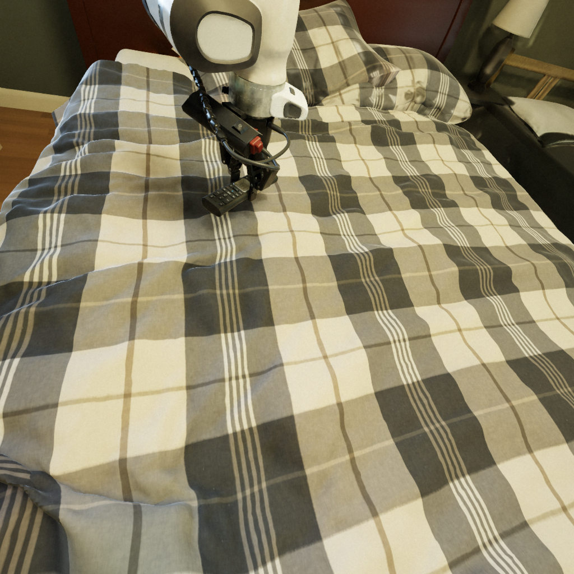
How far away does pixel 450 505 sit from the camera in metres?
0.407

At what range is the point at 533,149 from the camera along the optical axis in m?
1.494

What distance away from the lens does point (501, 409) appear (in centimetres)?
49.8

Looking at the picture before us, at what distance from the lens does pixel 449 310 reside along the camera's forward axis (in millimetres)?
624

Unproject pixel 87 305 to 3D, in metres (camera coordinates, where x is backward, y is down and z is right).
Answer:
(-0.447, 0.029, -0.314)

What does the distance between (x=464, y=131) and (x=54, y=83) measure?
214.0cm

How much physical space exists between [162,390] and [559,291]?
94.0cm

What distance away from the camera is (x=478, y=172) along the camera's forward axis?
0.991 metres

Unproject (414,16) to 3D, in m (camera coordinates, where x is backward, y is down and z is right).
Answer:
(-1.293, -1.228, 0.579)

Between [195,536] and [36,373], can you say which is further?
[36,373]

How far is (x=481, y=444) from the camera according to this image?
47.1cm

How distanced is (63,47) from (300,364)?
2.091 meters

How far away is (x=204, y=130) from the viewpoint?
829 millimetres

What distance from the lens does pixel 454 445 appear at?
1.498ft

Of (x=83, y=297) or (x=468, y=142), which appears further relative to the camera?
(x=468, y=142)

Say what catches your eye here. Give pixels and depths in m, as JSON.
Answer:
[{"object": "white pillow", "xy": [547, 121], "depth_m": 1.584}, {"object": "remote control", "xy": [223, 199], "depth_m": 0.567}, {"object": "lamp", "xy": [512, 14], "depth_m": 1.509}]

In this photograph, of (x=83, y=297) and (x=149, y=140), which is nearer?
(x=83, y=297)

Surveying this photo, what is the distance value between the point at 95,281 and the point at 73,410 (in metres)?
0.202
